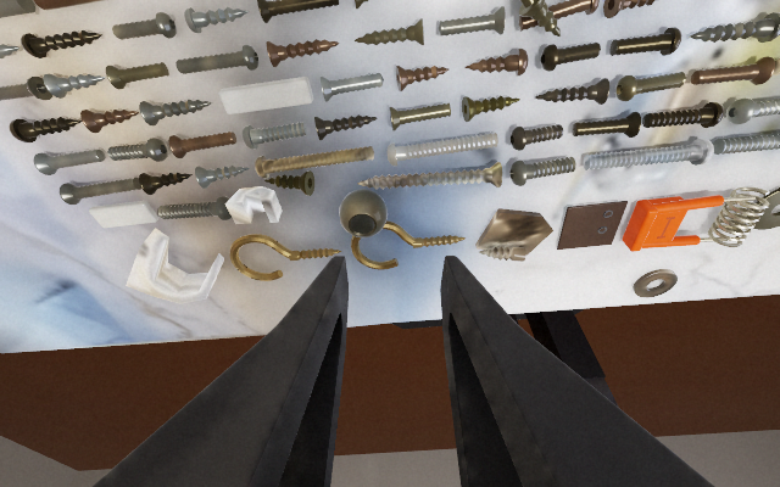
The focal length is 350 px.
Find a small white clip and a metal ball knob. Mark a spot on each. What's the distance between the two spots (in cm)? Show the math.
Small white clip: at (250, 200), depth ≈ 12.6 cm
Metal ball knob: at (368, 218), depth ≈ 13.1 cm
Gap in the image plane ≈ 4.3 cm
Depth gap = 13.1 − 12.6 = 0.5 cm
Total distance = √(gap in the image plane² + depth gap²) = √(4.3² + 0.5²) = 4.3 cm
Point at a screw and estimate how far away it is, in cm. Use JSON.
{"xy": [622, 88], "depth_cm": 10.3}
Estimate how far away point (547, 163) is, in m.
0.117
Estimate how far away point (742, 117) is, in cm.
10.5
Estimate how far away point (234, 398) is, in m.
0.045
